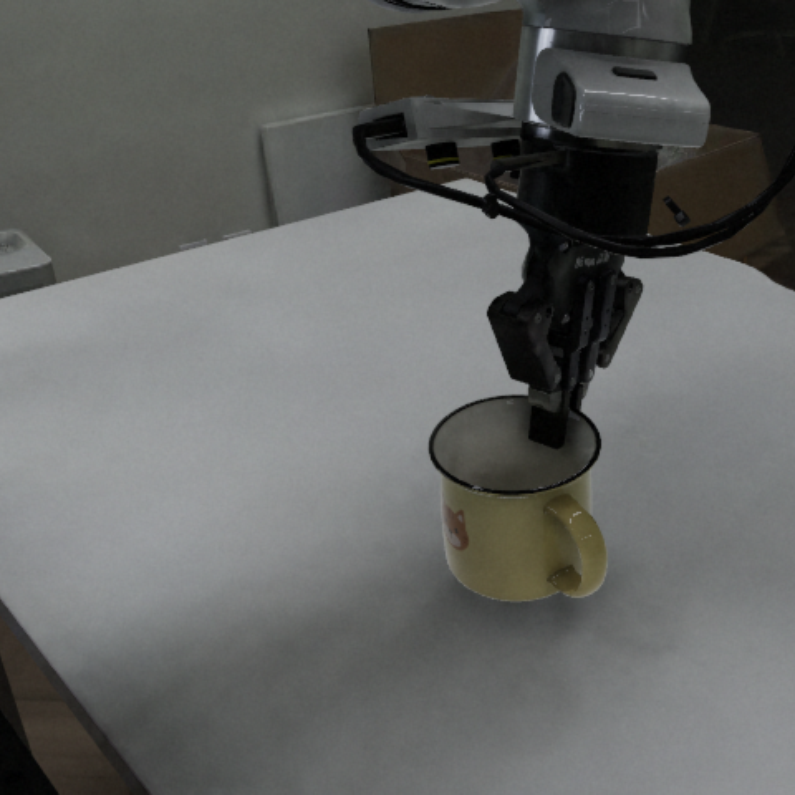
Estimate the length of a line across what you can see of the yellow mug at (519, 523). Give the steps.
True size ≈ 12.1 cm
Endpoints: (512, 394), (524, 601)
Size in the image = √((524 - 512)² + (601 - 394)²) = 207 px
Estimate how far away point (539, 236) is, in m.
0.53
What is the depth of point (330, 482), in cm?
72.1
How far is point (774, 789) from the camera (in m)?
0.48
